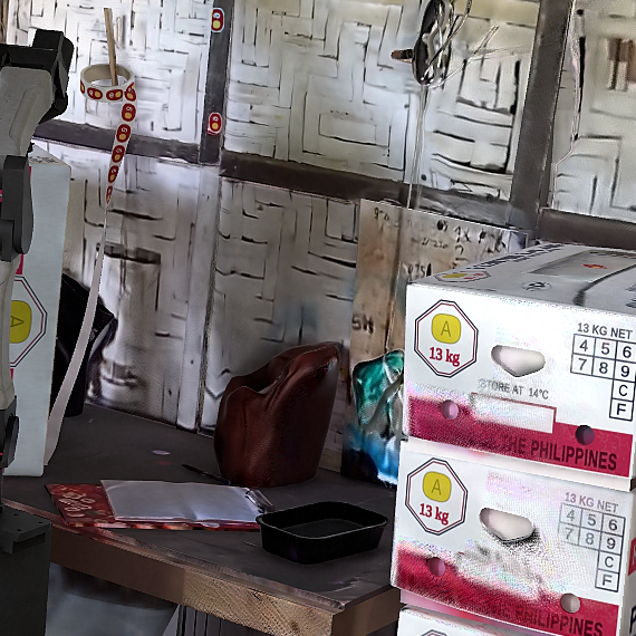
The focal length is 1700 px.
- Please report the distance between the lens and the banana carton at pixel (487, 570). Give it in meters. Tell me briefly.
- It's 2.34 m away.
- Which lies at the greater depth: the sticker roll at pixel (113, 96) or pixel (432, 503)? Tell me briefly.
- I'd go with the sticker roll at pixel (113, 96).
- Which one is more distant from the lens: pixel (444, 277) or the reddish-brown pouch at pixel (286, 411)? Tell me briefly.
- The reddish-brown pouch at pixel (286, 411), I'd say.
